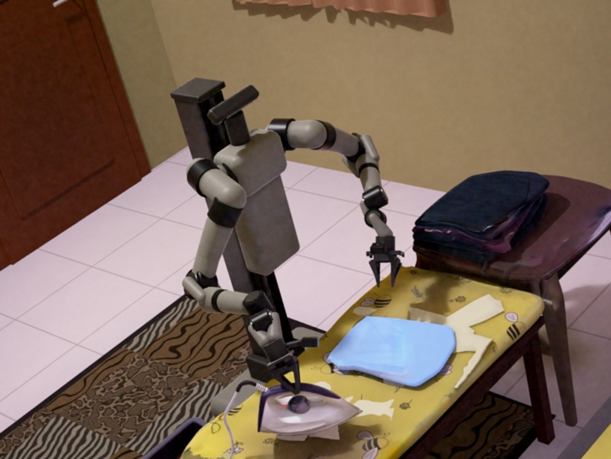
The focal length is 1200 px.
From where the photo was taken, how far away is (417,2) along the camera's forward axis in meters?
4.639

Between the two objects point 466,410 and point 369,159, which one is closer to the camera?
point 466,410

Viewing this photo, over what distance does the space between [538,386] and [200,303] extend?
1.037 m

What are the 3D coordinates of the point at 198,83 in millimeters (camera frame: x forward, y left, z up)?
(3475, 310, 423)

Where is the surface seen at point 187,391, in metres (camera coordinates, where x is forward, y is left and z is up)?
(4.304, 0.423, -0.579)

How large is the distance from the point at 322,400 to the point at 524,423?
3.055 ft

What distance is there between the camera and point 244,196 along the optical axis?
3292 mm

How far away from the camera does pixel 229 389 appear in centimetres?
392.4

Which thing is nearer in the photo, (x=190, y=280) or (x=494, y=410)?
(x=190, y=280)

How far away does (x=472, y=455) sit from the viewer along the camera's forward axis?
3672 millimetres

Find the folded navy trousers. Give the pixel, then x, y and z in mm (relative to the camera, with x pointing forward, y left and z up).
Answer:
(481, 206), at (3668, -539, 70)

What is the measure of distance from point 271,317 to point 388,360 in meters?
0.423

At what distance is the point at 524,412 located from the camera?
149.09 inches

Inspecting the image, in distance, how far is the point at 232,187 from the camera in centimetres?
327.6

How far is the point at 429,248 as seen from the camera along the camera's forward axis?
12.058 ft

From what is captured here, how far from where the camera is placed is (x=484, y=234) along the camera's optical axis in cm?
354.0

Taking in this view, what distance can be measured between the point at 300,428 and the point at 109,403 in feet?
4.841

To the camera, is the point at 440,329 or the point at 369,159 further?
the point at 369,159
